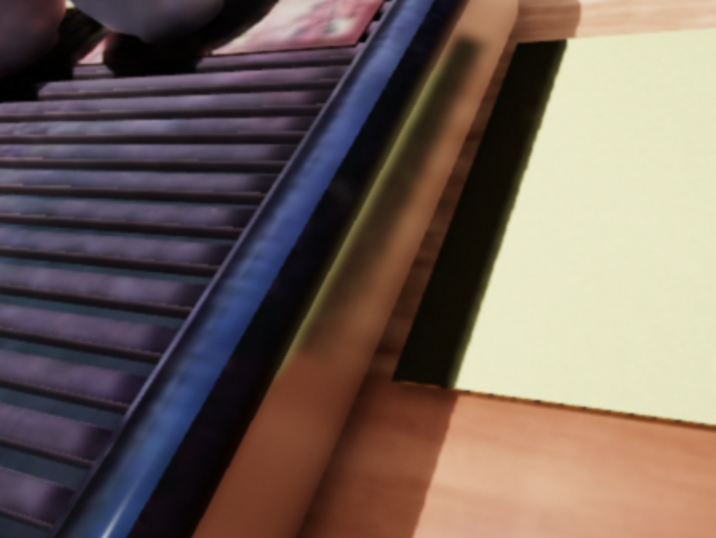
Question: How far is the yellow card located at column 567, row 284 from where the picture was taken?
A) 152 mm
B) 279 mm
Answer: A)

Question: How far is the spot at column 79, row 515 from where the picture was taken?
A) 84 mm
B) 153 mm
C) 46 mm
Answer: A)

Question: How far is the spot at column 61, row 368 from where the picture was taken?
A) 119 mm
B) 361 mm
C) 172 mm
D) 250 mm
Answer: A)

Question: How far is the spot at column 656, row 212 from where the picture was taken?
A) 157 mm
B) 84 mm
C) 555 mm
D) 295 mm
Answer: A)

